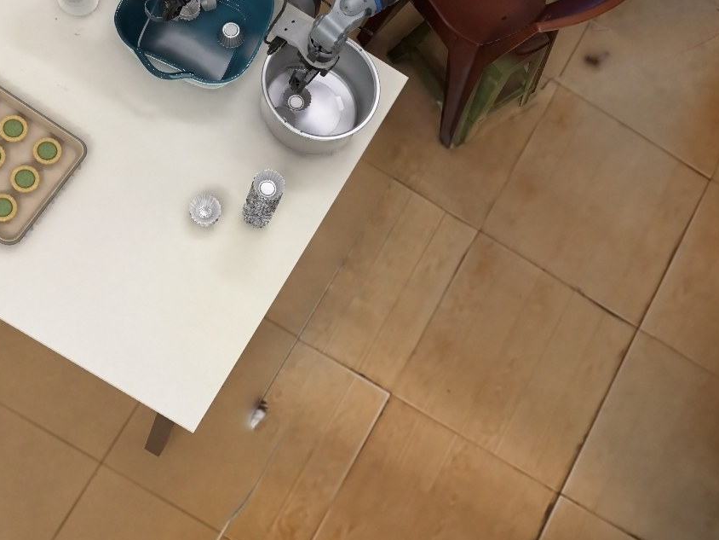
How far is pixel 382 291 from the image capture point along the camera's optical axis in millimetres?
3047

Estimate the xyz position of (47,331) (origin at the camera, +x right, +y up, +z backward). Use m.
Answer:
(-0.529, -0.104, -2.038)

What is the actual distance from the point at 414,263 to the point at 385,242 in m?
0.091

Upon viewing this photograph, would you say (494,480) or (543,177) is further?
(543,177)

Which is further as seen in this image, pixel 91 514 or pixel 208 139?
pixel 91 514

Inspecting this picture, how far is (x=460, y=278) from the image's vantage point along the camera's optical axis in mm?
3103

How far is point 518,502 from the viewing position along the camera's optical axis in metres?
2.975

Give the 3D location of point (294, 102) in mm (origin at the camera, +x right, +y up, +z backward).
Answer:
(-121, 311, -2245)

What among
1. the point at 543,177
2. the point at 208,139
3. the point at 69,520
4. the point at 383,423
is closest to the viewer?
the point at 208,139

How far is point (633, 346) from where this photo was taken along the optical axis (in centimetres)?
315.7

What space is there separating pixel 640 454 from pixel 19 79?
181.5cm

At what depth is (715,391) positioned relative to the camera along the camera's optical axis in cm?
317.4

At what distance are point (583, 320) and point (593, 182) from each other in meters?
0.389

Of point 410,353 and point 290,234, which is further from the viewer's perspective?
point 410,353

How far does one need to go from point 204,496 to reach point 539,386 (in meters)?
0.896

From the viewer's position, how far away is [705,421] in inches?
123.79

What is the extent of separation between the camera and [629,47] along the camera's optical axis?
3.405 m

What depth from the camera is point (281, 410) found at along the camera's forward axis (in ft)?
9.543

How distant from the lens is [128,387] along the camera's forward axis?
204.2 centimetres

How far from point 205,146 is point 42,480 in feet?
3.291

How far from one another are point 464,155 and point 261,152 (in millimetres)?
1096

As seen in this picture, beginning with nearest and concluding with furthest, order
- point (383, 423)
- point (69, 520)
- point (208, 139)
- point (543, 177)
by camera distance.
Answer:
point (208, 139) → point (69, 520) → point (383, 423) → point (543, 177)

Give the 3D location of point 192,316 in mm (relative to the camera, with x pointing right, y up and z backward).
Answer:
(-291, -82, -2099)
